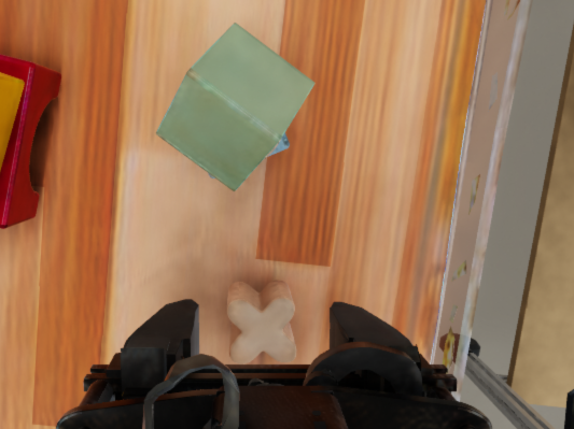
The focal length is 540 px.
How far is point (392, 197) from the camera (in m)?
0.222
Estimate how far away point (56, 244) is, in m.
0.225
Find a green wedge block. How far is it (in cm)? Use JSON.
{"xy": [227, 93], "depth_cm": 13.9}
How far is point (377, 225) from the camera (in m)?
0.223
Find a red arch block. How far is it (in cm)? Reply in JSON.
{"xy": [40, 88], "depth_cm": 19.5}
